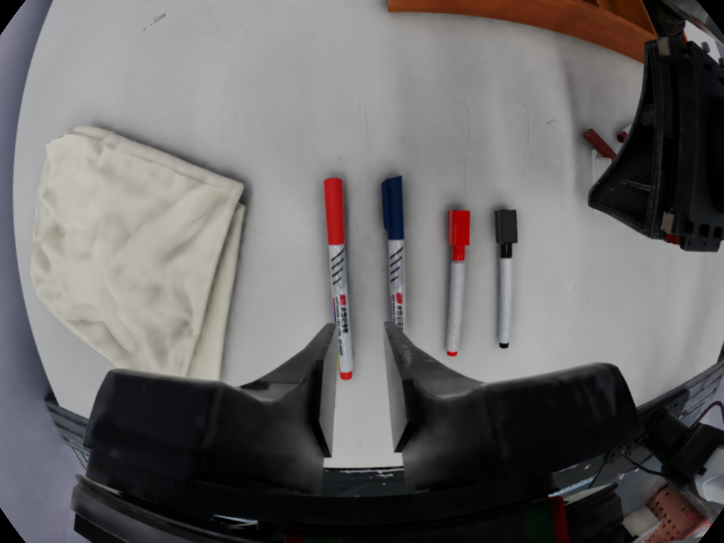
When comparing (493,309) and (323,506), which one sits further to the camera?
(493,309)

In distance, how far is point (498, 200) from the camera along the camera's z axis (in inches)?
7.65

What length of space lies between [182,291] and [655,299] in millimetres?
453

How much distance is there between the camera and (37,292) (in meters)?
0.17

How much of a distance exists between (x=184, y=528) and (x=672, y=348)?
0.48 m

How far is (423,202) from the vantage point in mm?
195

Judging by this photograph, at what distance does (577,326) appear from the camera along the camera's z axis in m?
0.21

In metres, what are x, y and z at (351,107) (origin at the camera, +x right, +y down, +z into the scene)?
(-0.007, -0.111, 0.181)

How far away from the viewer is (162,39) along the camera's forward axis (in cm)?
16.2

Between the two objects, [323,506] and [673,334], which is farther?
[673,334]

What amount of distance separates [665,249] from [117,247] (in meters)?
0.52

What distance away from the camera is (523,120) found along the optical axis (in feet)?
0.60

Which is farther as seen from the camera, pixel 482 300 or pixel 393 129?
pixel 482 300

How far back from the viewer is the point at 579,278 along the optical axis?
0.678ft

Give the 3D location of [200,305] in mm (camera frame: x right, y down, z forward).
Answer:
(-113, 24, 187)

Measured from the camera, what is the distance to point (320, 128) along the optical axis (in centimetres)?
18.4

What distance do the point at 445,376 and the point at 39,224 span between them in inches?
14.63
